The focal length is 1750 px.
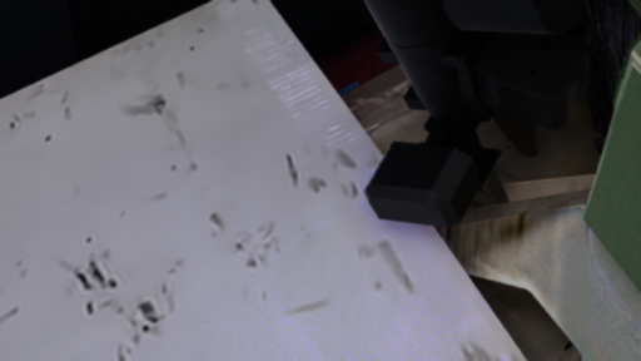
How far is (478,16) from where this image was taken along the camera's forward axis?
0.959 meters

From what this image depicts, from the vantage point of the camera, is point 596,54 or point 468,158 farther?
point 596,54

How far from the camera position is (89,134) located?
1100 mm

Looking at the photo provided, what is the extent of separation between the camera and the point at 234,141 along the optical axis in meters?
1.097

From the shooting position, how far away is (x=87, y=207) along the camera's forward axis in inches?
42.31

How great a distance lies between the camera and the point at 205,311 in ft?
3.416

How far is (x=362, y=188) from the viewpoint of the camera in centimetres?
108.1

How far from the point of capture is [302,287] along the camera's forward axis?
1.048 meters

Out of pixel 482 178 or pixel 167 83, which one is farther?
pixel 167 83

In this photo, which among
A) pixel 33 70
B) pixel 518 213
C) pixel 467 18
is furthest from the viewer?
pixel 33 70

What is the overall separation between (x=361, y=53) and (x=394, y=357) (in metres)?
0.642

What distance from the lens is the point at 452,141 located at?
1.055 metres

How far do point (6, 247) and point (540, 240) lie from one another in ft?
1.054

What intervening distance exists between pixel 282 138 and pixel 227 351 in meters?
0.148

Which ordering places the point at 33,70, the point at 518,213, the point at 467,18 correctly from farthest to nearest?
the point at 33,70
the point at 518,213
the point at 467,18

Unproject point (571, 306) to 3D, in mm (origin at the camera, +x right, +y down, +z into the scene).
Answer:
(144, 72, 1004)

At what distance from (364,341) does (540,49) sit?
0.199 m

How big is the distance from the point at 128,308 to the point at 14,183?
0.113 m

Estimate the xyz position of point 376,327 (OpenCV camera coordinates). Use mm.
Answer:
(33, 87, 1036)

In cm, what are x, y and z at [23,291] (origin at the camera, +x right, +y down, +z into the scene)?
(-17.8, 6.6, 104.7)

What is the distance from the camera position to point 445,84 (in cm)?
103.0

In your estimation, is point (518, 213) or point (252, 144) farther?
point (252, 144)

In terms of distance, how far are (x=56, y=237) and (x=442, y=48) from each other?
0.859 ft
